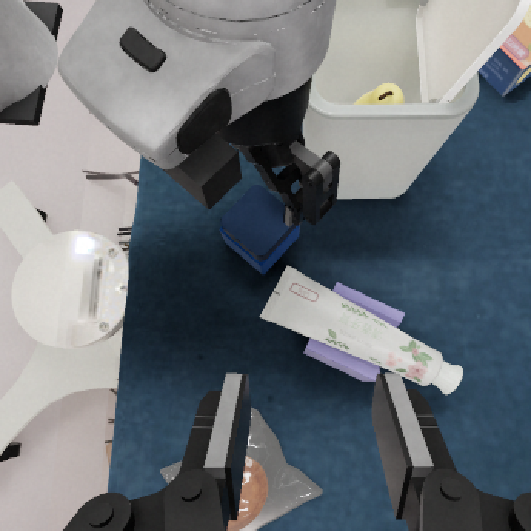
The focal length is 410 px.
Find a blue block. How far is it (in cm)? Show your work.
Position in the image: (270, 239)
Opposite edges: (234, 205), (284, 250)
Apparent span = sqrt((284 - 234)^2 + (250 - 205)^2) = 67 px
Actual span ≈ 7.3 cm
Depth = focal length * actual span / apparent span = 410 * 7.3 / 67 = 44.7 cm
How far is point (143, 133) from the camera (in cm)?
16.9
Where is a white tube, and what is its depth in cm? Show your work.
Position in the image: (365, 333)
Opposite edges: (274, 291), (438, 373)
Apparent span = sqrt((438 - 274)^2 + (373 - 291)^2) = 183 px
Actual span ≈ 17.1 cm
Depth = focal length * actual span / apparent span = 410 * 17.1 / 183 = 38.3 cm
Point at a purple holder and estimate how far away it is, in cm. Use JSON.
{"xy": [328, 356], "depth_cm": 38.3}
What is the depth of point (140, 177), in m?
0.494
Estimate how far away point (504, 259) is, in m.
0.476
